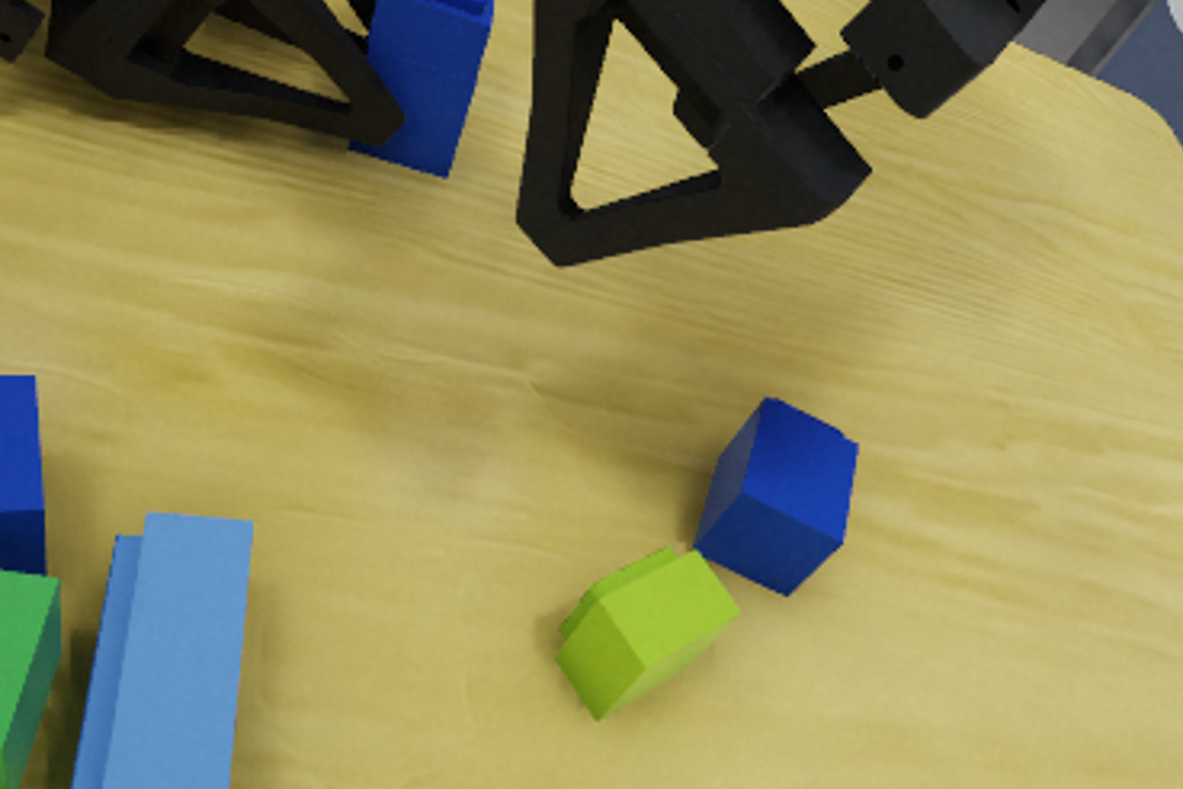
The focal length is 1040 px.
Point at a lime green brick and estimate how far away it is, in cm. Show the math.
Pixel: (642, 604)
Edge pixels: (564, 674), (715, 577)
Size in pixels = sqrt((715 - 564)^2 + (674 - 577)^2) = 179 px
True size: about 4.4 cm
Distance = focal length * true size / size in pixels = 1040 * 4.4 / 179 = 25.6 cm
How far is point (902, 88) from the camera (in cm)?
16.0
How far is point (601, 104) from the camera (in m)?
0.406
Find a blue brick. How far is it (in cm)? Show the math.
Pixel: (790, 457)
Edge pixels: (742, 576), (820, 420)
Size in pixels = sqrt((820 - 742)^2 + (576 - 420)^2) = 174 px
True size: about 5.1 cm
Distance = focal length * true size / size in pixels = 1040 * 5.1 / 174 = 30.5 cm
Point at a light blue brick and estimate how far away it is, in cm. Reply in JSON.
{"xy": [168, 598], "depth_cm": 19.4}
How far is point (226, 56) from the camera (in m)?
0.330
